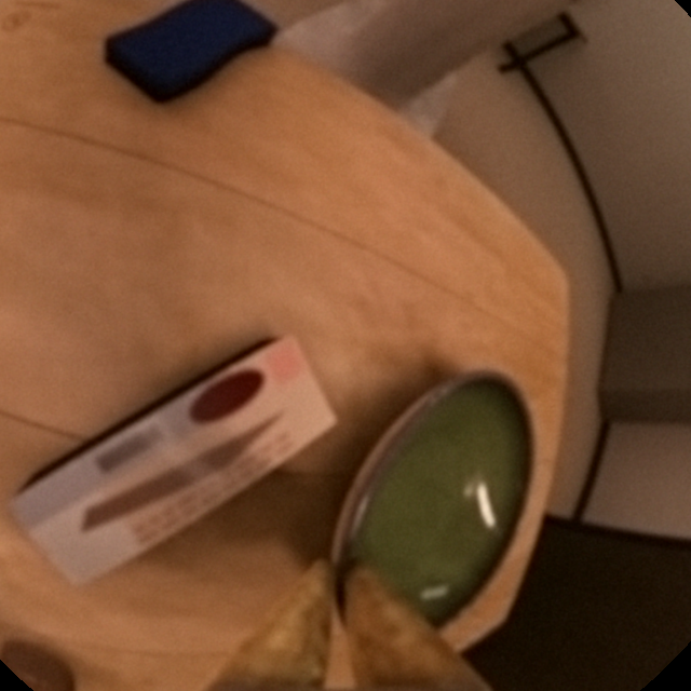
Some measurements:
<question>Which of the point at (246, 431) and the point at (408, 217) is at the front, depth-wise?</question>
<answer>The point at (246, 431).</answer>
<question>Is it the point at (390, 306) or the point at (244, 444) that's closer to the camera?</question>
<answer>The point at (244, 444).</answer>
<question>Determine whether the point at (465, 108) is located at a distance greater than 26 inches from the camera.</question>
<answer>Yes.</answer>
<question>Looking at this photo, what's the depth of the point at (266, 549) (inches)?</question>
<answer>~6.6 inches.</answer>
